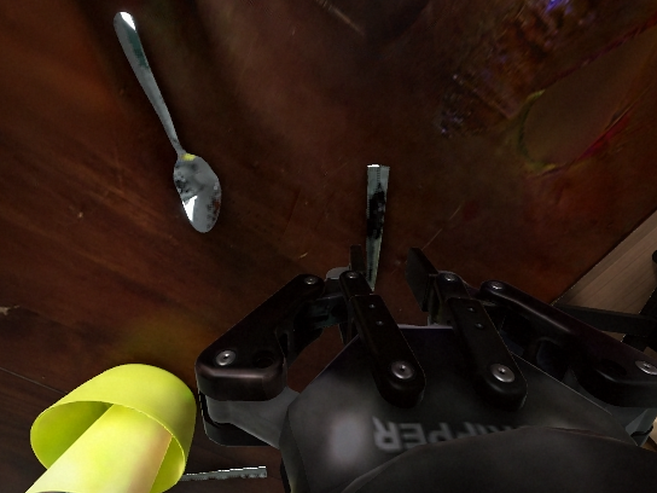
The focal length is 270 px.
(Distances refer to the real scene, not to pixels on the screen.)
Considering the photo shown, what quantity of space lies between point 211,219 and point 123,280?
0.11 metres

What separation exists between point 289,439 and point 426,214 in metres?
0.18

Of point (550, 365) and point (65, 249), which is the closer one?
point (550, 365)

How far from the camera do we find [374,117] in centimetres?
17.7

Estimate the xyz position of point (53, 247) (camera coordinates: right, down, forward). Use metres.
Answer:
(-0.211, -0.002, 0.226)

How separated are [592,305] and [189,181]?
1552 millimetres

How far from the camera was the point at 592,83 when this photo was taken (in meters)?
0.16

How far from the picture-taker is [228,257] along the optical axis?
224 millimetres

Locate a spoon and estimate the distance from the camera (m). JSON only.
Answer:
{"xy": [203, 190], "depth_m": 0.200}

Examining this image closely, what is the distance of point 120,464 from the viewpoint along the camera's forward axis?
0.22 meters

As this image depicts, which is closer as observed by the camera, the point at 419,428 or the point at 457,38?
the point at 419,428

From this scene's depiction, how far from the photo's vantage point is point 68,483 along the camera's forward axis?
199 millimetres

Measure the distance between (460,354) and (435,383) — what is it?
1.6 cm

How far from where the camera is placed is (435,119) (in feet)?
0.58

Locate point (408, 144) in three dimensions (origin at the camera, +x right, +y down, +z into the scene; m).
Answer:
(0.057, -0.072, 0.183)

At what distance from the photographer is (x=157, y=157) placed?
0.638ft

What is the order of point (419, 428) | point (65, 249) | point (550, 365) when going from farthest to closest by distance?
point (65, 249) → point (550, 365) → point (419, 428)

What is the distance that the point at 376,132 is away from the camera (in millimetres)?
181
